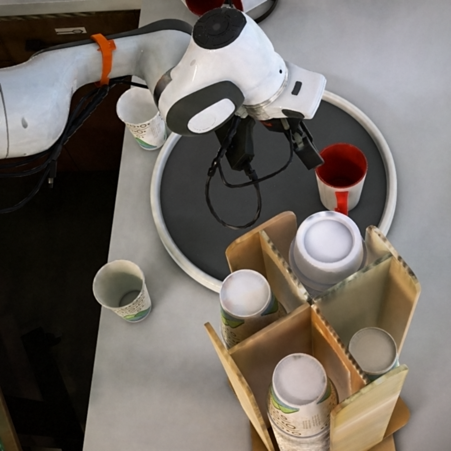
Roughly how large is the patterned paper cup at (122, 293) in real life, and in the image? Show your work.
True size ~ 8.6 cm
Edges: (112, 310), (139, 266)
Size in pixels = sqrt((139 - 112)**2 + (310 - 266)**2) = 52 px
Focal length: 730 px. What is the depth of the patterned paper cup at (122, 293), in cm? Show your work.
Depth = focal length * true size / size in pixels = 730 * 8.6 / 52 = 120.7 cm
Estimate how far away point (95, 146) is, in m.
2.23
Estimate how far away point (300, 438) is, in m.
0.86
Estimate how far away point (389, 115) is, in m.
1.42
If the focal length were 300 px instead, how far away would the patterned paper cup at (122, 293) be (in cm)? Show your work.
Depth = focal length * true size / size in pixels = 300 * 8.6 / 52 = 49.6 cm
